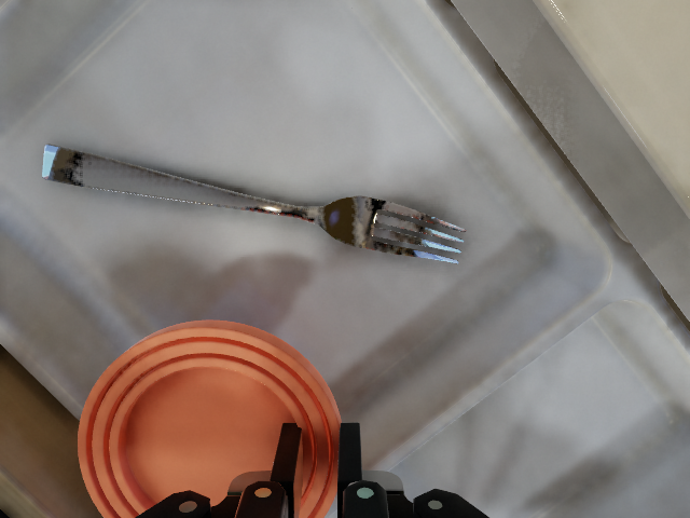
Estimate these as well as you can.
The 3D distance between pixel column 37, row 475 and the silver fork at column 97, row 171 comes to 133 mm.
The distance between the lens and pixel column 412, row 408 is 239 mm.
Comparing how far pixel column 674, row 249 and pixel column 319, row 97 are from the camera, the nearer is pixel column 674, row 249.
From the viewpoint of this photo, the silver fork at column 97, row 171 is 243 mm away.
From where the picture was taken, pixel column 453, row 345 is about 257 mm away.
